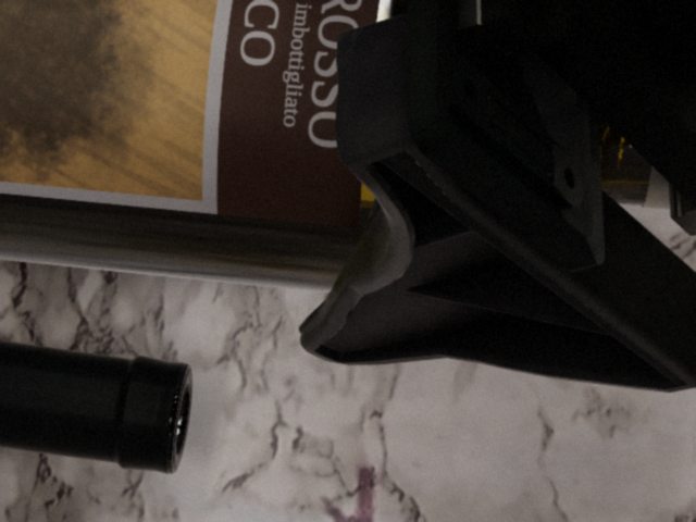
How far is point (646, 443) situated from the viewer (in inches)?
20.74

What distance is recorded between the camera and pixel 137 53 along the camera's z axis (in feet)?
1.06

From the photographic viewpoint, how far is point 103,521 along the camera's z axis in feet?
1.68

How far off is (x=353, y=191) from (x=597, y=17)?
0.230 feet

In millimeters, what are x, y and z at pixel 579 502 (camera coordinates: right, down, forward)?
(66, 69, 518)

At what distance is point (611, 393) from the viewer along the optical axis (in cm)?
53.4

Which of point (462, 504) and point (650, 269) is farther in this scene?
point (462, 504)

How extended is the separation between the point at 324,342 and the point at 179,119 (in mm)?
58

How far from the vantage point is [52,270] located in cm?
54.9

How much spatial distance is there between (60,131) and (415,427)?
8.83 inches

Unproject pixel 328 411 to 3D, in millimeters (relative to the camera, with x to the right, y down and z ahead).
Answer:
(-6, 44, 530)

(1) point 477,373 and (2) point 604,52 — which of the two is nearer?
(2) point 604,52

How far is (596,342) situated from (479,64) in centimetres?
8.6

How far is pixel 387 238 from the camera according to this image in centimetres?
29.3

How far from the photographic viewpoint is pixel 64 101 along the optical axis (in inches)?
12.85

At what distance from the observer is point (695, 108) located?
0.30 metres

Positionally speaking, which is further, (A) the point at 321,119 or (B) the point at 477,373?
(B) the point at 477,373
